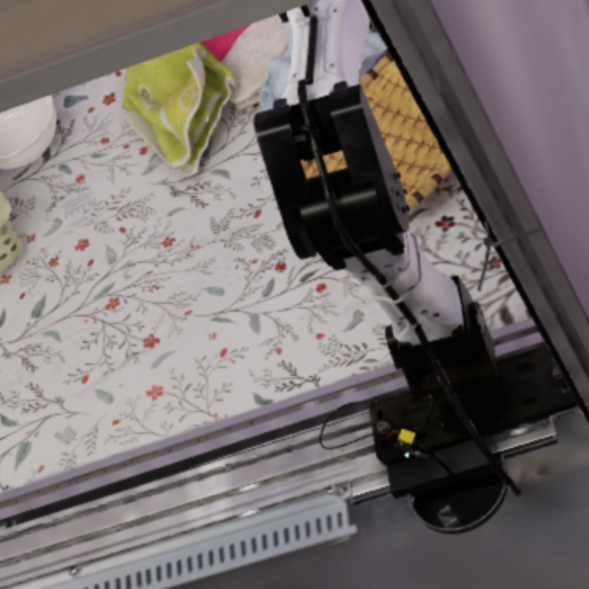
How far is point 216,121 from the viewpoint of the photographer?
89.94 inches

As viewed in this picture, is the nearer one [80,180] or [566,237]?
[566,237]

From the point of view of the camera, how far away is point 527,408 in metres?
1.958

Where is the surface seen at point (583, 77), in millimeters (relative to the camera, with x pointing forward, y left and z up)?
(1915, -266, 200)

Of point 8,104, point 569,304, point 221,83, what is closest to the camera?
point 8,104

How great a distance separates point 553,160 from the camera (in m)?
1.489

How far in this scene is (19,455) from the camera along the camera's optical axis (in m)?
2.180

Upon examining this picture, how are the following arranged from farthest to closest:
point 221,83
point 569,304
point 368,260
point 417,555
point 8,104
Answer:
point 221,83, point 417,555, point 368,260, point 569,304, point 8,104

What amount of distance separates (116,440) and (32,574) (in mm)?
158

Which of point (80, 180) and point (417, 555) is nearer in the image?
point (417, 555)

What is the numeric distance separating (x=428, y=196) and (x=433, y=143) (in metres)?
0.063

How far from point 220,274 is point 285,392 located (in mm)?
178

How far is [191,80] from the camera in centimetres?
229.8

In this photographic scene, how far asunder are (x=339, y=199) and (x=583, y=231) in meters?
0.218

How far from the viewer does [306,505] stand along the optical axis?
6.622 ft

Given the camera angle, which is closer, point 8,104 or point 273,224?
point 8,104

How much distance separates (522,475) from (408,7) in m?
0.845

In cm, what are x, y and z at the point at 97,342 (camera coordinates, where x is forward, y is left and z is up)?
(222.4, 20.7, -5.0)

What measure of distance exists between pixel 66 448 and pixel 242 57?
488 millimetres

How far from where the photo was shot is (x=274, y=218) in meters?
2.227

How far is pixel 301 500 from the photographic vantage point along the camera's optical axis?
79.65 inches

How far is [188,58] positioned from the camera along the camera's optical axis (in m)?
2.318

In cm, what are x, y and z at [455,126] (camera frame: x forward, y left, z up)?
(126.1, -9.7, 10.2)
